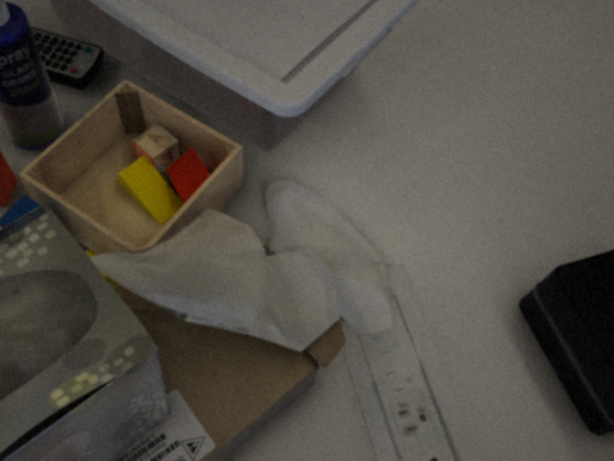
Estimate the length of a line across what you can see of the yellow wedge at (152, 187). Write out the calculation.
Real size ≈ 3.2 cm
Edge pixels: (136, 201), (164, 179)
Apparent size = √((164 − 136)² + (201 − 179)²) = 36 px
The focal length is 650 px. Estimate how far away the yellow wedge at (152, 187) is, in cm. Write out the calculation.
Depth = focal length × real size ÷ apparent size = 650 × 3.2 ÷ 36 = 57.8 cm
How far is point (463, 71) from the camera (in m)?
0.69
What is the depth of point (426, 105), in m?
0.66
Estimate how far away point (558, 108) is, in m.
0.67
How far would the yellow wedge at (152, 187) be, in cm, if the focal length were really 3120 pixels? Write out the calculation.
Depth = focal length × real size ÷ apparent size = 3120 × 3.2 ÷ 36 = 277.3 cm
